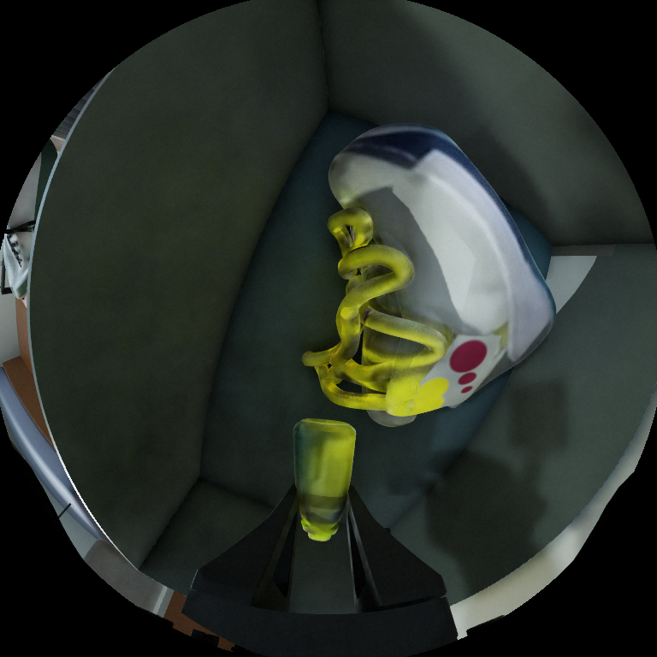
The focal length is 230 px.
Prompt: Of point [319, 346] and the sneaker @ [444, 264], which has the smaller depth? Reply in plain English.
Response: When point [319, 346] and the sneaker @ [444, 264] are compared by distance to the camera, the closer is the sneaker @ [444, 264].

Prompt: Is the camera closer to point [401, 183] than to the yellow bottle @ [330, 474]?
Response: yes

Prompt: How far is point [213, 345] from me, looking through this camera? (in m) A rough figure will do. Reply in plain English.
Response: The distance from the camera to point [213, 345] is 0.13m.

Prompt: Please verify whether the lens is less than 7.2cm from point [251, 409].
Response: no

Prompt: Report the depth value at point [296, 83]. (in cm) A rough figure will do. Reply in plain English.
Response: The z-distance from the camera to point [296, 83] is 6cm.

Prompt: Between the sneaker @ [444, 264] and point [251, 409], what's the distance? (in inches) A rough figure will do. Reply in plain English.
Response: The estimated distance from point [251, 409] to the sneaker @ [444, 264] is 6in.

